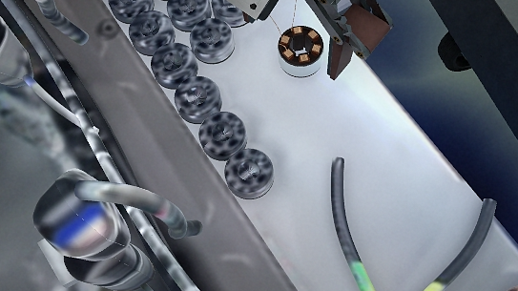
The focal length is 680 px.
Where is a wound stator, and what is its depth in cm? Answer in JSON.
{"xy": [292, 35], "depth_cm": 52.7}
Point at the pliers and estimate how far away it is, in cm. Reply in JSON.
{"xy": [347, 243], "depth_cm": 47.0}
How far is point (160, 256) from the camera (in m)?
0.45
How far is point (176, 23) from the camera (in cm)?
54.8
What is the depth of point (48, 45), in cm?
52.7
